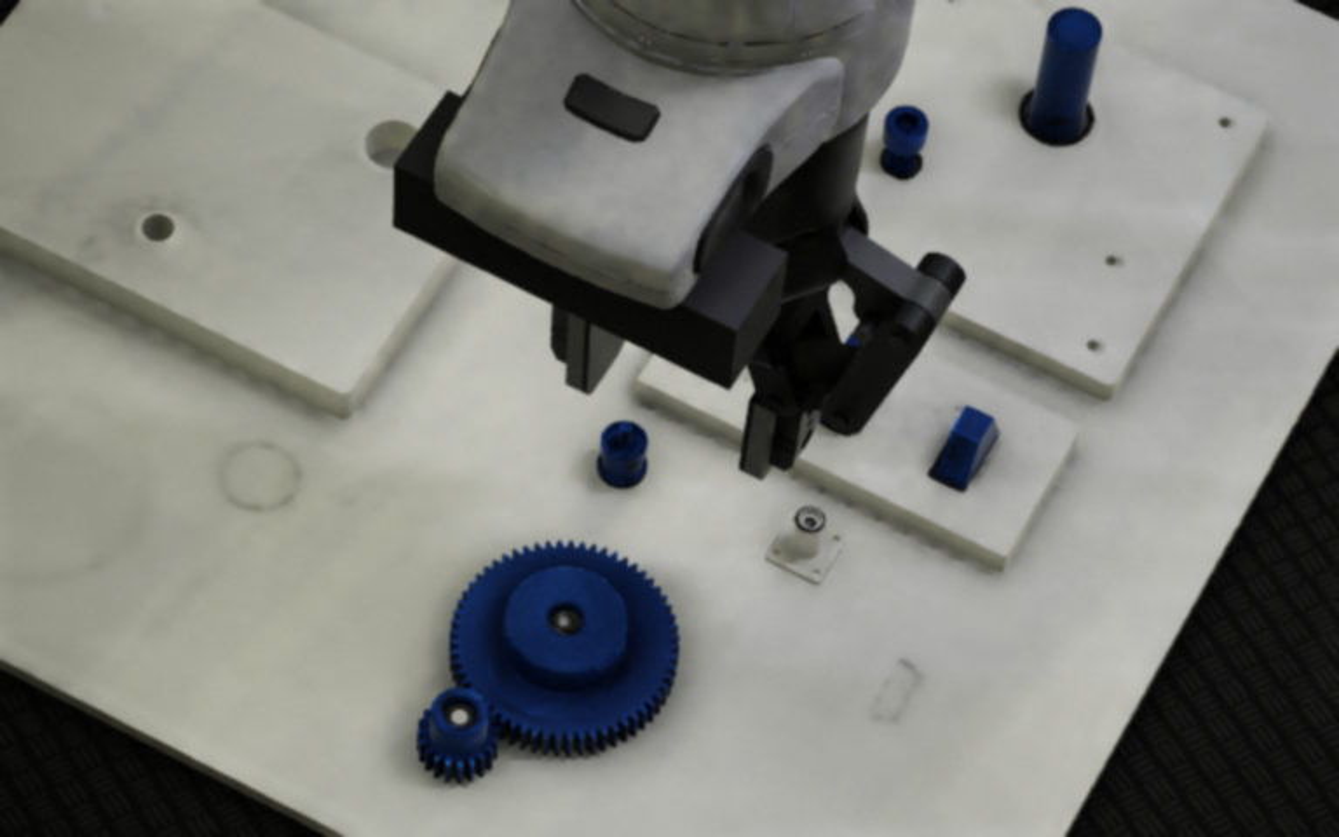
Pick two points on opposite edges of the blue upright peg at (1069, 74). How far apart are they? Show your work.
Real span ≈ 1.6 cm
Edge pixels: (1039, 68), (1093, 79)
Apparent span = √((1093 − 1039)² + (79 − 68)²) = 55 px
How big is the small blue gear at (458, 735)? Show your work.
Real span ≈ 2.2 cm
Edge pixels: (417, 731), (498, 739)
Apparent span = √((498 − 417)² + (739 − 731)²) = 81 px
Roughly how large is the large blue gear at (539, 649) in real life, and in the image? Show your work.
Real span ≈ 6.2 cm
Edge pixels: (449, 649), (679, 649)
Apparent span = 679 − 449 = 230 px
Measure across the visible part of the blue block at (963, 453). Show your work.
Real span ≈ 2.2 cm
Edge pixels: (950, 481), (984, 413)
Apparent span = √((984 − 950)² + (481 − 413)²) = 76 px
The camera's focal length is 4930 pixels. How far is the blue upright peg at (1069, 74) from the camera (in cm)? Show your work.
Distance from the camera = focal length × real span ÷ apparent span = 4930 × 1.6 ÷ 55 = 143.4 cm
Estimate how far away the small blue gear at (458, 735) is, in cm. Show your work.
Distance from the camera = focal length × real span ÷ apparent span = 4930 × 2.2 ÷ 81 = 133.9 cm
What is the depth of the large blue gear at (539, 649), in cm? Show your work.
Distance from the camera = focal length × real span ÷ apparent span = 4930 × 6.2 ÷ 230 = 132.9 cm
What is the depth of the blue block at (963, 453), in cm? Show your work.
Distance from the camera = focal length × real span ÷ apparent span = 4930 × 2.2 ÷ 76 = 142.7 cm
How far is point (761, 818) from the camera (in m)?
1.322
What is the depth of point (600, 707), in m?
1.325
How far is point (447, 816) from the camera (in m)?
1.316
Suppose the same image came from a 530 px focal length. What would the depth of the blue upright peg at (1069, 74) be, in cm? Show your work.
Distance from the camera = focal length × real span ÷ apparent span = 530 × 1.6 ÷ 55 = 15.4 cm
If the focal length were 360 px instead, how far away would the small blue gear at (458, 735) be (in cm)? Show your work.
Distance from the camera = focal length × real span ÷ apparent span = 360 × 2.2 ÷ 81 = 9.8 cm
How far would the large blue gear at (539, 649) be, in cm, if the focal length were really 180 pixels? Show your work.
Distance from the camera = focal length × real span ÷ apparent span = 180 × 6.2 ÷ 230 = 4.9 cm
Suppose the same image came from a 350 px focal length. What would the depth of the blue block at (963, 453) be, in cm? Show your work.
Distance from the camera = focal length × real span ÷ apparent span = 350 × 2.2 ÷ 76 = 10.1 cm
